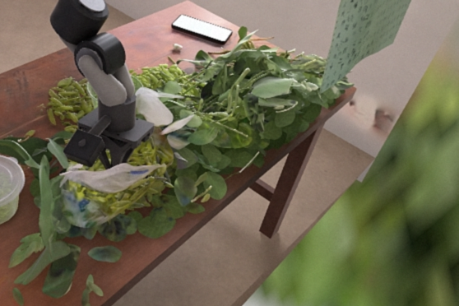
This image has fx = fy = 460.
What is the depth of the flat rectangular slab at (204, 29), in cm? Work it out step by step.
Physical span ≈ 16.3 cm
Endpoints: (174, 20), (229, 38)
Apparent span = √((229 - 174)² + (38 - 20)²) = 58 px
Depth = focal length · physical span / apparent span = 460 · 16.3 / 58 = 129.3 cm
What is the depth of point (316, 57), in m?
1.19
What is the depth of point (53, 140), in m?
0.85
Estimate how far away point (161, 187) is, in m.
0.79
